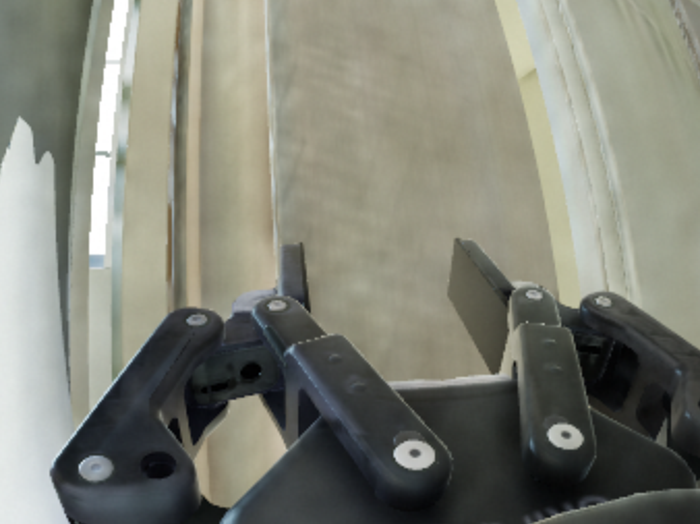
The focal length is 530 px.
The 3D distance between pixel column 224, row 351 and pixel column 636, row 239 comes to 29 centimetres.
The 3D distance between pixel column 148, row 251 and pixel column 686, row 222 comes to 37 centimetres.
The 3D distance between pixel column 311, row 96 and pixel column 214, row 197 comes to 6 centimetres.
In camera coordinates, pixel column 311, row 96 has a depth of 23 centimetres.
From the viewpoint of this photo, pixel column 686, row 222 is 35 centimetres away.
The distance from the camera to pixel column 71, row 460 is 7 centimetres.
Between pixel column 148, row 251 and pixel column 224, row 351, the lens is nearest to pixel column 224, row 351.
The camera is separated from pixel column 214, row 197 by 22 centimetres.
